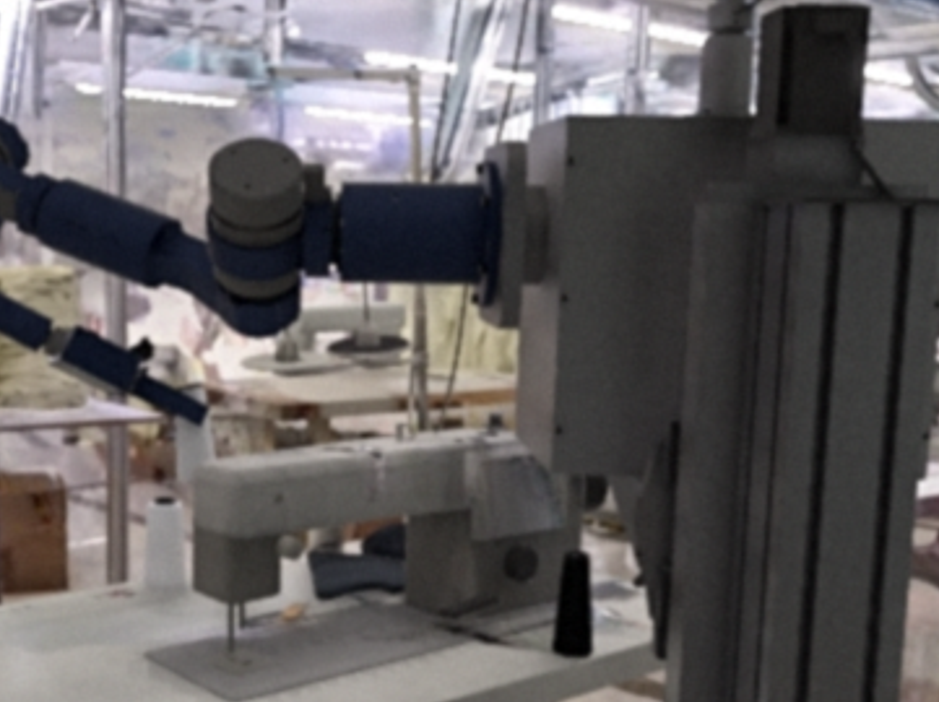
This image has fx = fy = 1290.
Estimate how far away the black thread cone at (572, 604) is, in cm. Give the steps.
Actual span ≈ 11.9 cm
Edges: (572, 549), (572, 657)
Apparent span = 657 - 549 = 108 px
Distance = focal length * actual span / apparent span = 1290 * 11.9 / 108 = 142.1 cm
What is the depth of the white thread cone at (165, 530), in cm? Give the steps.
Actual span ≈ 11.8 cm
Edges: (165, 497), (165, 590)
Apparent span = 590 - 497 = 93 px
Distance = focal length * actual span / apparent span = 1290 * 11.8 / 93 = 163.7 cm
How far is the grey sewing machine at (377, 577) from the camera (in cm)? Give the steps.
Actual span ≈ 24.8 cm
Edges: (350, 442), (394, 662)
Apparent span = sqrt((394 - 350)^2 + (662 - 442)^2) = 224 px
Distance = focal length * actual span / apparent span = 1290 * 24.8 / 224 = 142.8 cm
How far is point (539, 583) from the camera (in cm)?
159.5
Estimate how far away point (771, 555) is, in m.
0.785
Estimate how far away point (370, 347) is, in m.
1.829
